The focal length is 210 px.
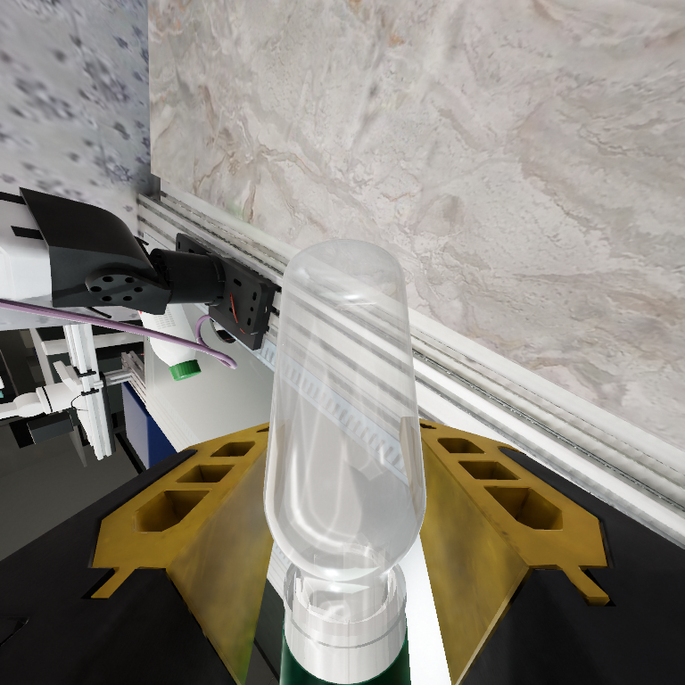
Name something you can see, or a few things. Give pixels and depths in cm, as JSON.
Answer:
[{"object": "clear plastic bottle", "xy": [339, 409], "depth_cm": 5.3}]

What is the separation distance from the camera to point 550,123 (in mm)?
126

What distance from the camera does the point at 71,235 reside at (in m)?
0.16

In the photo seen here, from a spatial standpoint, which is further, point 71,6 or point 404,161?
point 71,6

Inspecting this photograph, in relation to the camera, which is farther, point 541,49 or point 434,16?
point 434,16

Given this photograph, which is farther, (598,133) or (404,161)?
(404,161)

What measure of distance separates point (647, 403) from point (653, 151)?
0.462ft

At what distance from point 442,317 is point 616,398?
0.12 m

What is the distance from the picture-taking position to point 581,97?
0.12 meters

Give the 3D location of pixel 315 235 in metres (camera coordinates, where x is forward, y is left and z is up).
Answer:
(0.225, 0.029, 0.115)

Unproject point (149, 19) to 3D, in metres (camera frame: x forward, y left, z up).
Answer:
(0.293, 0.269, 0.450)

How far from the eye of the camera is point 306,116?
20.4 centimetres

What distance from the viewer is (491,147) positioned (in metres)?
0.14

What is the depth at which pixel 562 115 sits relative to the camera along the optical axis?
0.12 meters

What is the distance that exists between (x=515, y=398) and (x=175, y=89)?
56.4cm

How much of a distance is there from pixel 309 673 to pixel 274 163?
0.34 meters

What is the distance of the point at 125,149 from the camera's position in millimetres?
373

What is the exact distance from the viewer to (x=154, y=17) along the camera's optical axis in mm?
286
